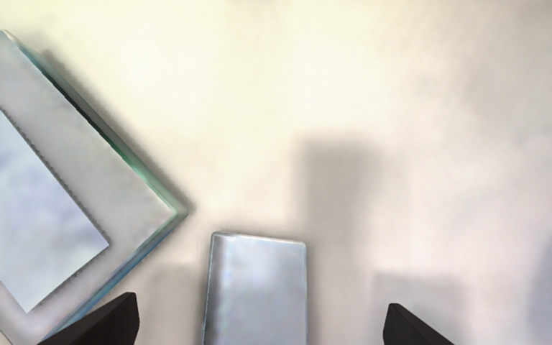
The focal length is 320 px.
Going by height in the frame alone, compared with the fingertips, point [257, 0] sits higher.
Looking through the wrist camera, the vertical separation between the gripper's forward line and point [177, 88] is 62 millimetres up.
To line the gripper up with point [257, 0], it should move 5 millimetres left and 100 millimetres up.
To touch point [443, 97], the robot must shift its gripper 81 millimetres right, 58 millimetres up and 71 millimetres forward.
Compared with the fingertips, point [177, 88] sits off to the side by 40 millimetres left.
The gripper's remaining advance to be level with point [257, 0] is 89 millimetres.
